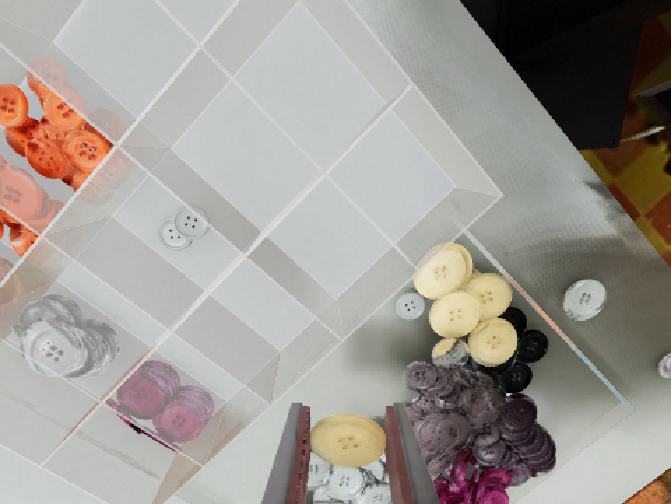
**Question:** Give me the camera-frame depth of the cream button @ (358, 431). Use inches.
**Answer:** 4.8

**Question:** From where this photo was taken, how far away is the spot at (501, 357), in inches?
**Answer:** 7.5

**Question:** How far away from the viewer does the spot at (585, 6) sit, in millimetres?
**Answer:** 540

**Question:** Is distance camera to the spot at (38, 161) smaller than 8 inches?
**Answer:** Yes.

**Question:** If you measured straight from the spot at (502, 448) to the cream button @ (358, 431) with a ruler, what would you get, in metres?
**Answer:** 0.145

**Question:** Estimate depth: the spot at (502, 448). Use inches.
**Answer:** 8.2

